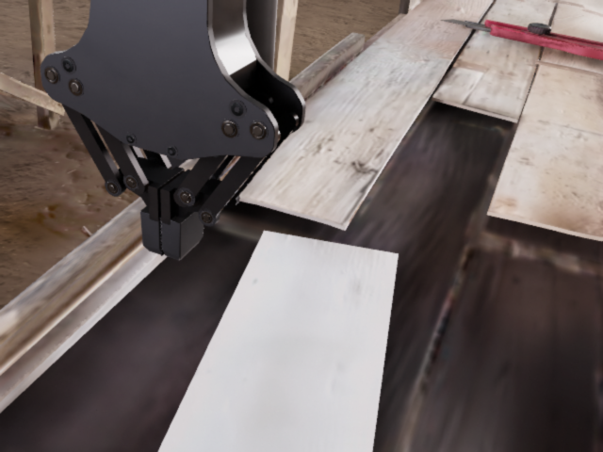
Input: The red utility knife located at (559, 41) to the stop bar located at (46, 300), how far?
(A) 15.1 centimetres
(B) 7.7 centimetres
(C) 58.4 centimetres
(D) 29.7 centimetres
Output: C
Input: Pixel (90, 72) to pixel (252, 282), how far?
(A) 6.1 centimetres
(B) 13.1 centimetres
Output: B
Input: Pixel (308, 167) to pixel (356, 274), how far?
(A) 5.3 centimetres
(B) 10.3 centimetres
(C) 2.7 centimetres
(D) 1.4 centimetres
Output: B
Input: Pixel (29, 321) to pixel (526, 39), how far?
(A) 36.5 centimetres
(B) 22.6 centimetres
(C) 95.3 centimetres
(D) 59.0 centimetres
Output: D
Input: I need to know which is nearer the camera, pixel (90, 72) or the stop bar located at (46, 300).
(A) the stop bar located at (46, 300)
(B) pixel (90, 72)
Output: B
Input: is the red utility knife located at (559, 41) closer than 200 centimetres to the camera
(A) Yes
(B) No
Output: A
Input: Depth reading at pixel (356, 274)?
(A) 32.6 centimetres
(B) 22.1 centimetres
(C) 48.1 centimetres
Output: A
